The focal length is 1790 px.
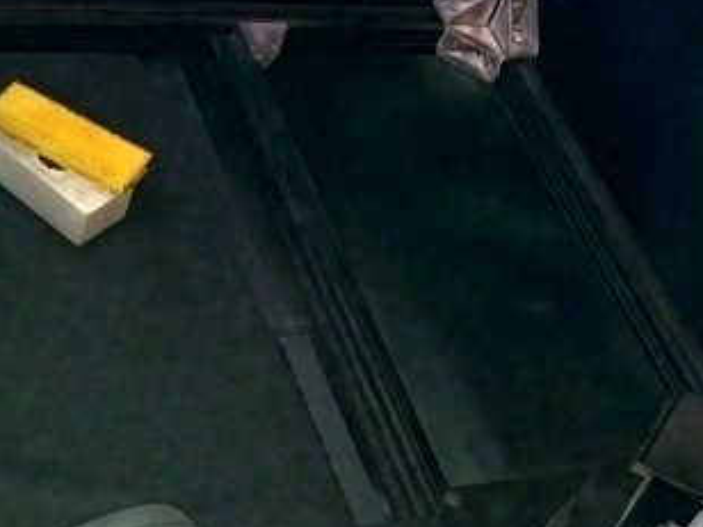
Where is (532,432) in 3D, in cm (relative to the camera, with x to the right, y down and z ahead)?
(8.4, 7.8, 83.6)

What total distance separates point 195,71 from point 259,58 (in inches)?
1.41

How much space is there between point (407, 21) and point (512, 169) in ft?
0.349

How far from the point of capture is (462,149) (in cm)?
96.7

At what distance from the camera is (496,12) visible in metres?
1.009

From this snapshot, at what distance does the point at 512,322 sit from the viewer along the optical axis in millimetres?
883

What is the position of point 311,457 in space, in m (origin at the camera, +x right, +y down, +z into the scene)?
(-0.017, 0.084, 0.783)

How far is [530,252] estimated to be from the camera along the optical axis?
0.925 m

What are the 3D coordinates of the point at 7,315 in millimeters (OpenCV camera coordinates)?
(-151, 23, 785)

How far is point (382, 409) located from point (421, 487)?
42mm

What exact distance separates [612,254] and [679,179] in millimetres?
67

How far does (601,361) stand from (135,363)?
0.238 metres

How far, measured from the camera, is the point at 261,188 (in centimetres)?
88.9

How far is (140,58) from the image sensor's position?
0.937 meters

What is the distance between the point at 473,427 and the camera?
0.826 meters

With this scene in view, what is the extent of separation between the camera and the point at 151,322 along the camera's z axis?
0.808 meters

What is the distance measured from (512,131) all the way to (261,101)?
155mm

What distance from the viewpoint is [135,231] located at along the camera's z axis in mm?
845
